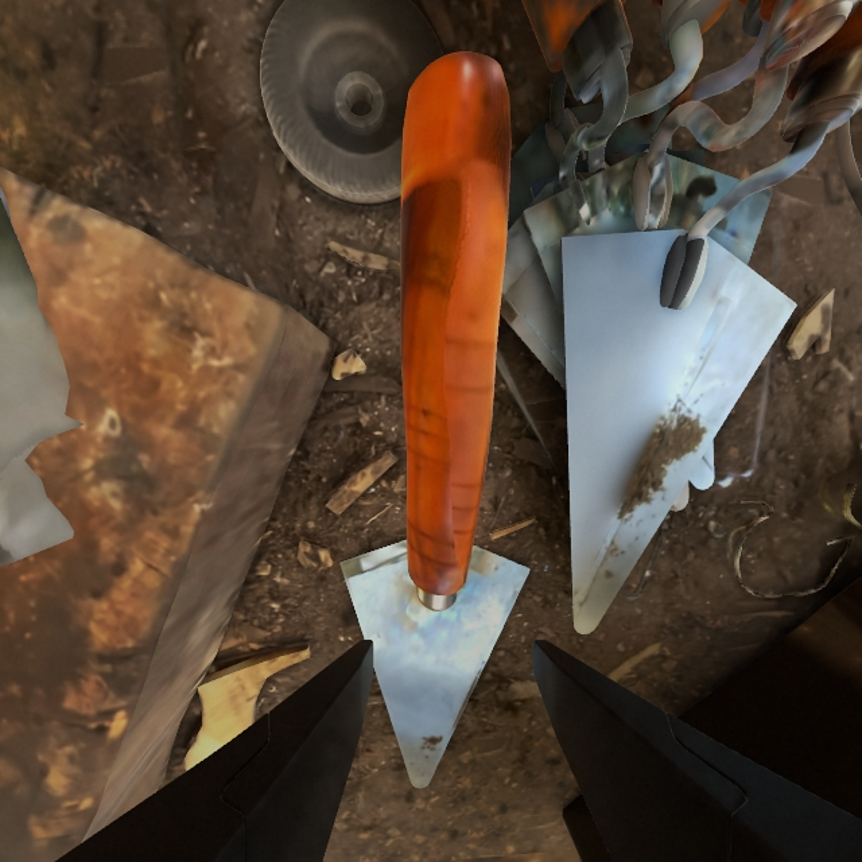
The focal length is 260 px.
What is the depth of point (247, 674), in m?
0.182
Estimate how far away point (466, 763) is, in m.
0.207
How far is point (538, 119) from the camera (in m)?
0.151
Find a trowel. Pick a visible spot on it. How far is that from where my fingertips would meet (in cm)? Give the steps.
Where the fingertips would meet: at (452, 649), depth ≈ 8.3 cm
Trowel: at (454, 206), depth ≈ 6.5 cm
Forward = object depth - fingertip depth = 6.5 - 8.3 = -1.8 cm
Right of the fingertips ≈ -0.1 cm
Down from the fingertips ≈ -12.6 cm
Total distance = sqrt(forward^2 + right^2 + down^2) = sqrt((-1.8)^2 + (-0.1)^2 + (-12.6)^2) = 12.7 cm
